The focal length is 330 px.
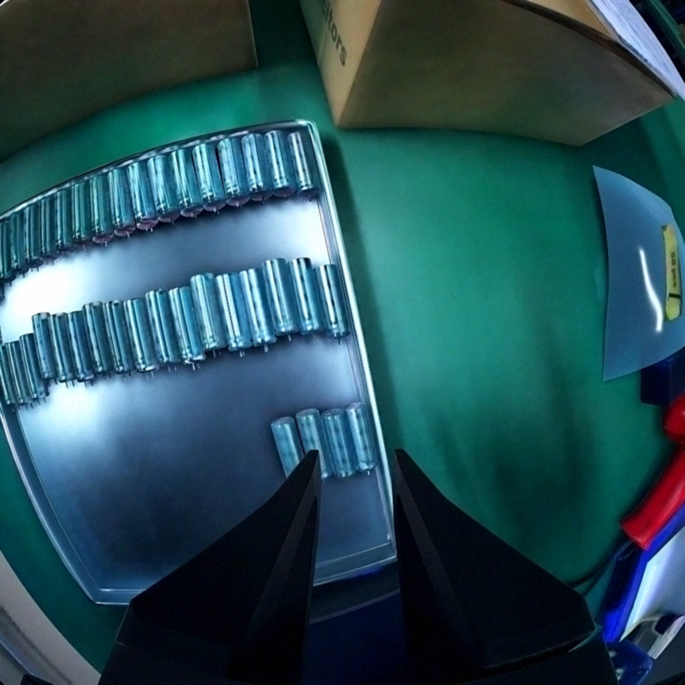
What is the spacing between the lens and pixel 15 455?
132 millimetres

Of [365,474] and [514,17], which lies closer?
[514,17]

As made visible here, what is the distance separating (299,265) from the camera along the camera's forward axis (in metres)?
0.172

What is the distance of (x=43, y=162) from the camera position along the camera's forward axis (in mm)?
143

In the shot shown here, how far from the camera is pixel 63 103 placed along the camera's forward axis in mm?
122

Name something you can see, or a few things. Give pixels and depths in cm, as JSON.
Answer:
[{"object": "capacitor", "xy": [281, 426], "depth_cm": 17.4}, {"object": "plastic bag", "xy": [655, 305], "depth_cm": 22.6}]

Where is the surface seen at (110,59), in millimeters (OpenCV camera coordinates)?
(-137, -168, 109)

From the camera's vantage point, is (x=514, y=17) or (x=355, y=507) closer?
(x=514, y=17)

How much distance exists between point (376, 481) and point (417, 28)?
0.252 meters

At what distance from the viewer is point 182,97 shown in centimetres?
16.4

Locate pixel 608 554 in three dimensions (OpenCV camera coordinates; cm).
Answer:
(37.6, 30.0, 29.3)

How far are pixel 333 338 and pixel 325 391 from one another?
0.035m

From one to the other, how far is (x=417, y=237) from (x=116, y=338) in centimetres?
19.1

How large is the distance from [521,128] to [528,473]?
0.289 metres

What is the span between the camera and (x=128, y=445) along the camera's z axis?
16.8 cm

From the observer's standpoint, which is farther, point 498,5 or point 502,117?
point 502,117

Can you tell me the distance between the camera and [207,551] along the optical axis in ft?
0.156

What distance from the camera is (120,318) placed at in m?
0.154
